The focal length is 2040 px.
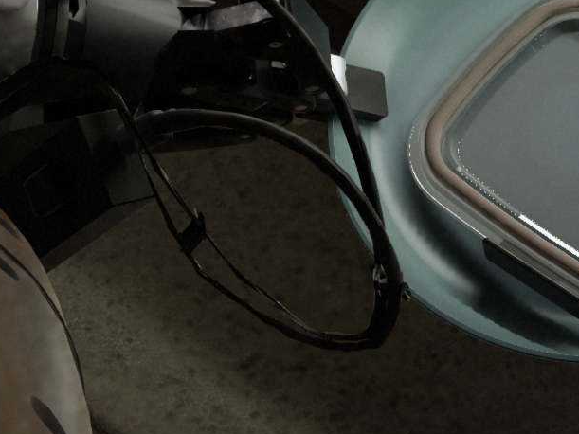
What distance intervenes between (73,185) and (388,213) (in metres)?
0.18

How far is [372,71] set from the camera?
88.0cm

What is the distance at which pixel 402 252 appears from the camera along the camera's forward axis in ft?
2.77

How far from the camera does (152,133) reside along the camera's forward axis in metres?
0.69

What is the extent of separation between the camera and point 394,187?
34.11 inches

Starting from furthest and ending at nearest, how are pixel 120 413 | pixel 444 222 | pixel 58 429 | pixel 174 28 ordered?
pixel 120 413 → pixel 444 222 → pixel 174 28 → pixel 58 429

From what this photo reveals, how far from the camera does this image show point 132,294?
1.19m

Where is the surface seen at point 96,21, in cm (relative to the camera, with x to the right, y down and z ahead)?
(-7.3, -7.4, 77.2)

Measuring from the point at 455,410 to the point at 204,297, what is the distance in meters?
0.16

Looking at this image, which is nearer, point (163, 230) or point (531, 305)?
point (531, 305)

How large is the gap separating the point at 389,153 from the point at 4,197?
0.19 metres

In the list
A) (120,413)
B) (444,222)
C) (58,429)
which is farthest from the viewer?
(120,413)

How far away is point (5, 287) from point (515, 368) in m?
0.77

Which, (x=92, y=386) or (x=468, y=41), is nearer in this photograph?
(x=468, y=41)

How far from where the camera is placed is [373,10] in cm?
89.2

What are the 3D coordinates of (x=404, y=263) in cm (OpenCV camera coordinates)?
(4.7, 1.9, 84.0)

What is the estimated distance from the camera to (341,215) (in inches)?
47.54

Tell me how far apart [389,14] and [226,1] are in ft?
1.34

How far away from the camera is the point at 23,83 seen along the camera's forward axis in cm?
64.5

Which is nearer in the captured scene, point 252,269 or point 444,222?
point 444,222

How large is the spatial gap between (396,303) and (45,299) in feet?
0.98

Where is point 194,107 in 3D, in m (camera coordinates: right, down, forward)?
(-0.039, -0.045, 0.839)

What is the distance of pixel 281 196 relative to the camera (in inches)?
47.90
